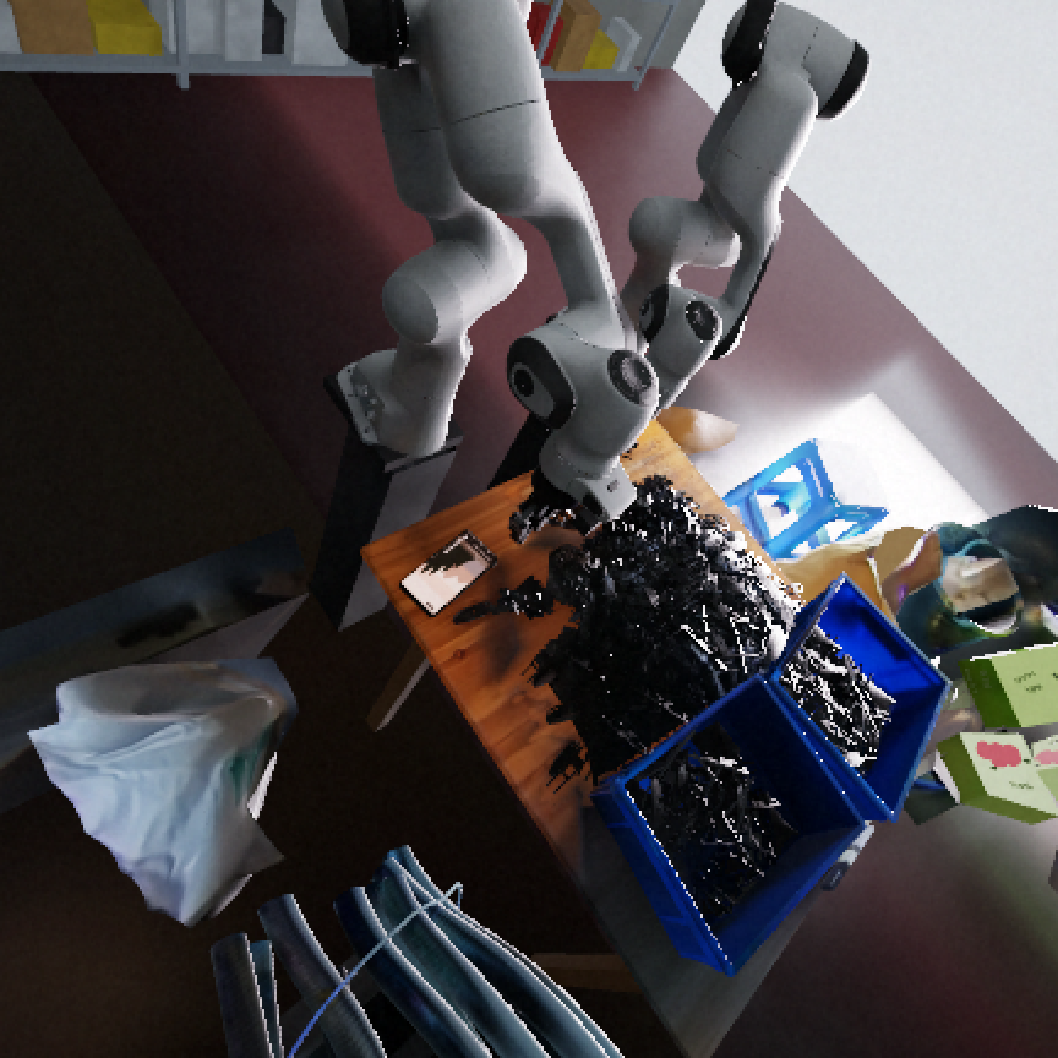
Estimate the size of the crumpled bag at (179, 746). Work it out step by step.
Real span ≈ 38.3 cm
Edge pixels: (125, 666), (263, 869)
Span in pixels = √((263 − 125)² + (869 − 666)²) = 245 px
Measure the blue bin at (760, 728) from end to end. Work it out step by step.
Real span ≈ 34.4 cm
Edge pixels: (645, 893), (827, 767)
Span in pixels = √((827 − 645)² + (893 − 767)²) = 221 px
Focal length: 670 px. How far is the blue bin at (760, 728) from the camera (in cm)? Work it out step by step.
Distance from the camera = focal length × real span / span in pixels = 670 × 34.4 / 221 = 104.3 cm
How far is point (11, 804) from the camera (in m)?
1.301
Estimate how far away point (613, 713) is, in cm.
106.0
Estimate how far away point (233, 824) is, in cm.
98.1
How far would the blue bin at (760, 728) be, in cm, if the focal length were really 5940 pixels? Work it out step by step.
Distance from the camera = focal length × real span / span in pixels = 5940 × 34.4 / 221 = 924.6 cm
